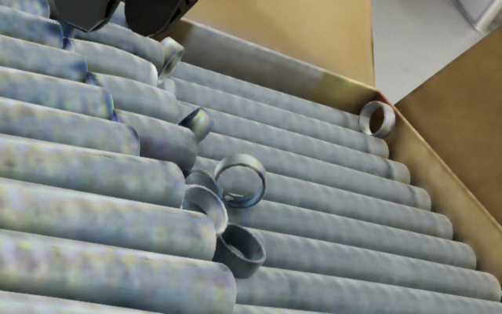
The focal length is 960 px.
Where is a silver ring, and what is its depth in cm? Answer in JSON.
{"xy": [257, 196], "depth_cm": 32.4}
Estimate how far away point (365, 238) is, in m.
0.366
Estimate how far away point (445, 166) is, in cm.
43.9
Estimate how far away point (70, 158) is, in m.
0.256
